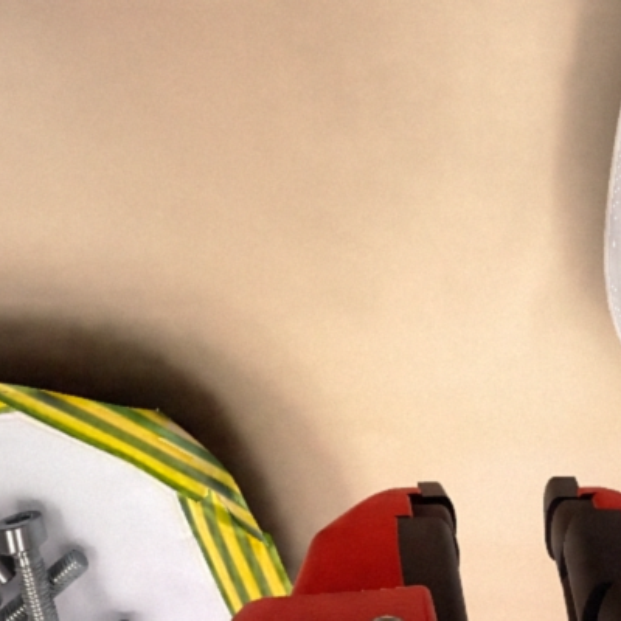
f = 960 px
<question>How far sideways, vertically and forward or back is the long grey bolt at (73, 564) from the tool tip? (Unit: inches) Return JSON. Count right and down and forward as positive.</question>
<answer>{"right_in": -3.2, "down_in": 1.5, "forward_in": 1.9}</answer>
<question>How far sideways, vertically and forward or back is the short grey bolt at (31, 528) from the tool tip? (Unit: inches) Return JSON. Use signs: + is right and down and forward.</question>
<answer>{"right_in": -3.4, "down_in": 1.0, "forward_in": 1.7}</answer>
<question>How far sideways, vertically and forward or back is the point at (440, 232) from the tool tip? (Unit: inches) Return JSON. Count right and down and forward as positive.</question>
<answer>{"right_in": 0.0, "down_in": -1.4, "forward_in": 2.1}</answer>
